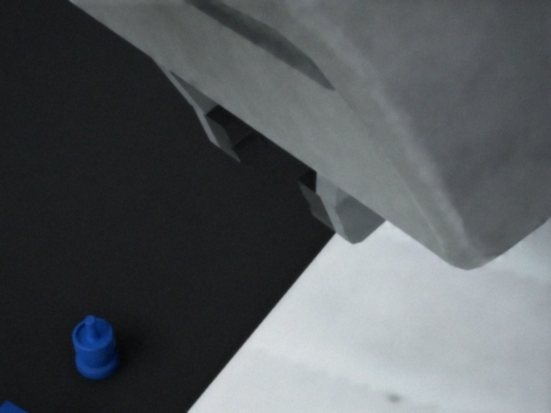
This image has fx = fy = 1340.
Please report the distance between the lens and the surface at 123,366. Answer in centimeters. Tell me briefly.
=> The depth is 43.4 cm.
What's the depth to the small blue cylindrical component near 86,338? Answer in centimeters. Tell me briefly.
=> Approximately 42.4 cm.
What distance is the surface at 90,94 from the camera at? Answer in centimeters. Tell me briefly.
=> 52.4 cm.
what is distance of the surface at 525,55 to the camera
Answer in centimeters. Tell me briefly.
=> It's about 23.2 cm away.
If you measured from the camera, would the surface at 145,30 or the surface at 176,101 be closer? Tell me briefly.
=> Looks like the surface at 145,30.
What's the distance between the small blue cylindrical component near 86,338 and the surface at 145,30? Answer in centimeters. Tell me briefly.
=> My estimate is 13.9 cm.
